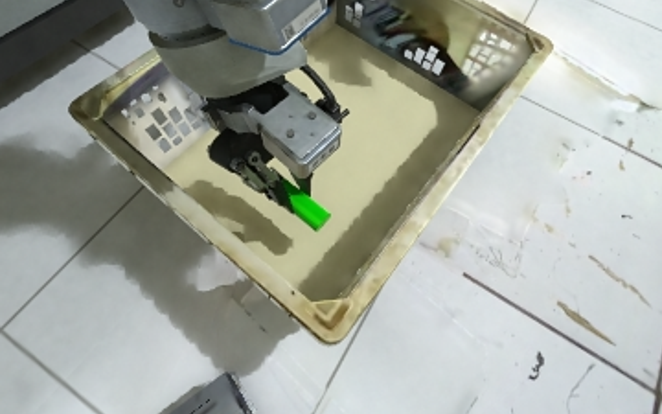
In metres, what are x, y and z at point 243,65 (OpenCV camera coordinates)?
(-0.053, -0.089, 0.233)

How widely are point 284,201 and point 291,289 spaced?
0.314 ft

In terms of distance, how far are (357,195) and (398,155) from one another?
8.2 centimetres

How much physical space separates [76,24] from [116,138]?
0.843 ft

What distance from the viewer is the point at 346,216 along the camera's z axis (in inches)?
18.80

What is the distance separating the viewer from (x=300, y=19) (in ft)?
0.592

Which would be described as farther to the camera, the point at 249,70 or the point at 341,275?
the point at 341,275

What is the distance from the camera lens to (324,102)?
273 millimetres

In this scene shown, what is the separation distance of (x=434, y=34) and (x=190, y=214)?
0.395 meters

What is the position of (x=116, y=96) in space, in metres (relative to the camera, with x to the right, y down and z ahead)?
(-0.204, -0.109, 0.373)

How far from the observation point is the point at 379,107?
540 millimetres

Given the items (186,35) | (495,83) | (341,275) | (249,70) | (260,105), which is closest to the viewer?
(186,35)

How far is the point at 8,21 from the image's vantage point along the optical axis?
42.2 cm

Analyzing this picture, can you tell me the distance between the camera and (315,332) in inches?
11.46

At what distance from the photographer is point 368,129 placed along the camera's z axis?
0.525m

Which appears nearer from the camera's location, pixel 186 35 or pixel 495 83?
pixel 186 35

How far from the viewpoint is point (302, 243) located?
0.462 metres
